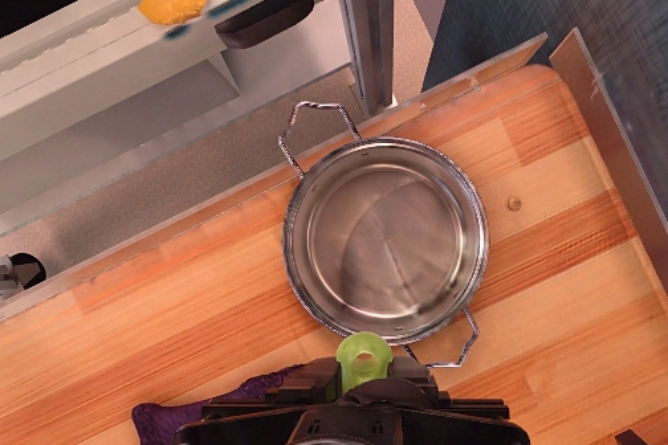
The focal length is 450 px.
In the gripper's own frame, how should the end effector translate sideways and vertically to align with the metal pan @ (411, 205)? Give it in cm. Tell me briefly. The gripper should go 2.2 cm right and 7.8 cm up.
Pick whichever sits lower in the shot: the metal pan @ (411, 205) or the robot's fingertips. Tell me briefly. The robot's fingertips are lower in the shot.
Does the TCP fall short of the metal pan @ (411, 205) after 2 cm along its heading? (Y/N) Y
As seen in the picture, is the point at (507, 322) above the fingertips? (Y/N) Y.
